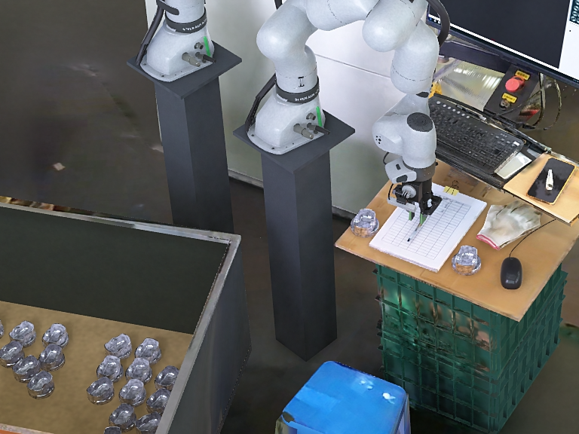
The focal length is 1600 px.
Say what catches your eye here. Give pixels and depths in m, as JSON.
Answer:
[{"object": "phone", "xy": [565, 170], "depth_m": 4.308}, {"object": "black keyboard tray", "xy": [468, 169], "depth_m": 4.313}, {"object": "work glove", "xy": [503, 217], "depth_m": 4.425}, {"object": "small white box", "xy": [512, 166], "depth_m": 4.329}, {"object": "silver piston", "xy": [358, 224], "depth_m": 4.456}]

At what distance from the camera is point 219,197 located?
4.970 m

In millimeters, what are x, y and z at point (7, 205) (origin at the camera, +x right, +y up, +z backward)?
(-807, 33, -4579)

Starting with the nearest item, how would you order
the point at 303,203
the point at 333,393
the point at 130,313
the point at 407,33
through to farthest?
the point at 407,33, the point at 333,393, the point at 303,203, the point at 130,313

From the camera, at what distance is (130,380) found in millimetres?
4616

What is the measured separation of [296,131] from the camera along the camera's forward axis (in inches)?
169.56

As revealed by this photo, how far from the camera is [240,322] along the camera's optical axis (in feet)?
15.045

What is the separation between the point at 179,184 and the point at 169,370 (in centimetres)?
60.6

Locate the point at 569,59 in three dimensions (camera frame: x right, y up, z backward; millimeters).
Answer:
(746, 419, -4259)

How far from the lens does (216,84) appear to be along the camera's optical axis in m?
4.692

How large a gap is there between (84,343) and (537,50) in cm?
159.8

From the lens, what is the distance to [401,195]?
14.009ft

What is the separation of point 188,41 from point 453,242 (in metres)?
0.948

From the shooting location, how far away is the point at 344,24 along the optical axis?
404.6 centimetres

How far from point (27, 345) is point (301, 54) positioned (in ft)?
4.242

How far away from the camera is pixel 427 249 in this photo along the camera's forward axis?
4380mm

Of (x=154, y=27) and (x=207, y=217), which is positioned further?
(x=207, y=217)

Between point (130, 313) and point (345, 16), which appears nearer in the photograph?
point (345, 16)
